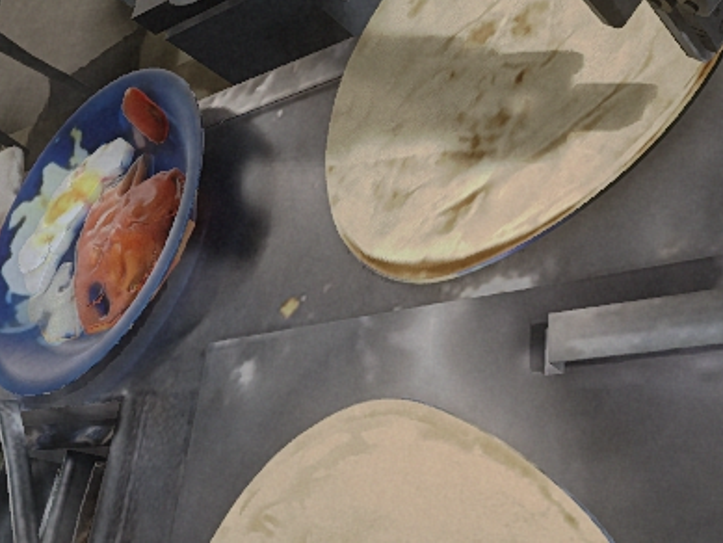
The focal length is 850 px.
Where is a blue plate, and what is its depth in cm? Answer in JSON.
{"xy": [4, 354], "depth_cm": 57.8}
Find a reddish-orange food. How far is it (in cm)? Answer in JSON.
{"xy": [90, 274], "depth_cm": 57.0}
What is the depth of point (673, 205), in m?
0.35
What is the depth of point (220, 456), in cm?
44.7
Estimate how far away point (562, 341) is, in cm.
33.1
